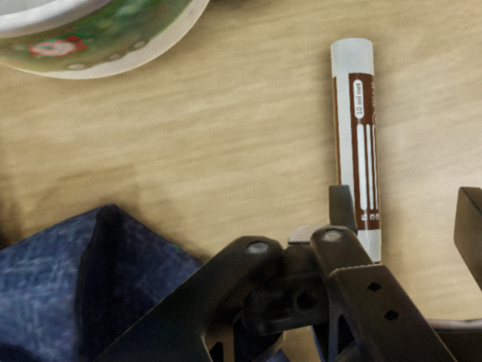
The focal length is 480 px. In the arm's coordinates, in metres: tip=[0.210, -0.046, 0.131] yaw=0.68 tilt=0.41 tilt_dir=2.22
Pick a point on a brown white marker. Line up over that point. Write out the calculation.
Brown white marker: at (360, 55)
Going straight down, the gripper lands at: (383, 211)
Error right in the picture ≈ -0.012 m
Error up in the picture ≈ 0.064 m
Picture right, in the arm's axes = (cos(yaw), sin(yaw)) = (cos(0.68), sin(0.68)) = (0.778, 0.629)
Picture up, in the arm's axes = (-sin(yaw), cos(yaw)) = (-0.629, 0.778)
Move = error right × picture right + error up × picture up = -0.012 × (0.778, 0.629) + 0.064 × (-0.629, 0.778) = (-0.050, 0.042) m
New position = tip + move = (0.210, -0.046) + (-0.050, 0.042) = (0.160, -0.004) m
Distance to move = √((-0.050)² + 0.042²) = 0.065 m
Lined up before the move (within 0.02 m)? 0.065 ≥ 0.02, so no
